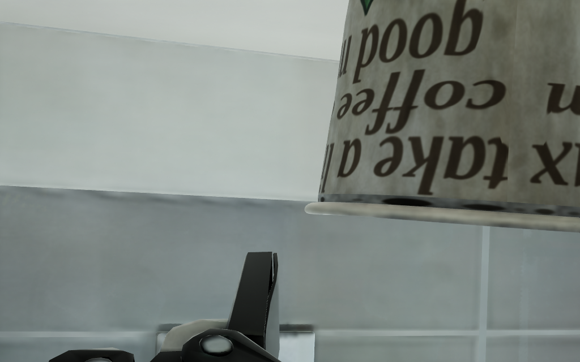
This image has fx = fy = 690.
**Checking: how far is the spot at pixel (429, 191) from my camera right now?**
14.2 centimeters.

**What's the depth to the spot at pixel (247, 109)?**
50.2 centimeters.

**In the actual world, the spot at pixel (179, 78) is how far from the spot at pixel (225, 291)?**
15.7 centimeters.

**What is the Euclidean distance between the spot at pixel (429, 191) and the spot at pixel (117, 108)?**
36.8 centimeters.

**So is the spot at pixel (179, 78) further from the camera than 73 centimeters, would you say?**
No.

**How far is the spot at pixel (292, 151) to the spot at pixel (247, 109)?**
4.6 centimeters.

